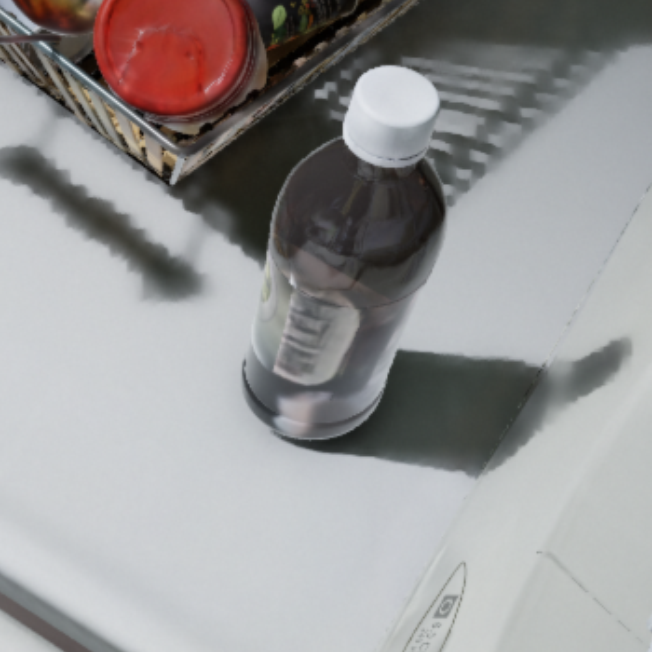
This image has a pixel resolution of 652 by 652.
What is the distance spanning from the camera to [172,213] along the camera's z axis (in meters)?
0.647

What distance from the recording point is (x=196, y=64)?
543 millimetres

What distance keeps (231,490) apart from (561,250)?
0.751 feet

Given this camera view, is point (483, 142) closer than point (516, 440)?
No

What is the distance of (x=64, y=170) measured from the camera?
65.0cm

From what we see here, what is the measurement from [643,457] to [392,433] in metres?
0.123

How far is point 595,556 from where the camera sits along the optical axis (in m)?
0.492

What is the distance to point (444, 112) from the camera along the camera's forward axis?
72.6cm

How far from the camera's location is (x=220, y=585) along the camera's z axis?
53.7cm

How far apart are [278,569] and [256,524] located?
22 mm

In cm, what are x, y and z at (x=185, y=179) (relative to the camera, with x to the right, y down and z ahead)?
(-7.1, -7.4, 66.1)

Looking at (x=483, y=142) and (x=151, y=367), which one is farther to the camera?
(x=483, y=142)

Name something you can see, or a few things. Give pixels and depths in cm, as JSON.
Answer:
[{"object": "clear bottle", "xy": [315, 353], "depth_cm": 52.2}]

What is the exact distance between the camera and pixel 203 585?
1.758 ft

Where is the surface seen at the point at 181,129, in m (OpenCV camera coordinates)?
(-0.068, -0.094, 0.624)

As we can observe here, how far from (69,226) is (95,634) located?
0.667ft

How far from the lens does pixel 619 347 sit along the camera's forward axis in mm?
581

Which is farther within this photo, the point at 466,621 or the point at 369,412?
the point at 369,412
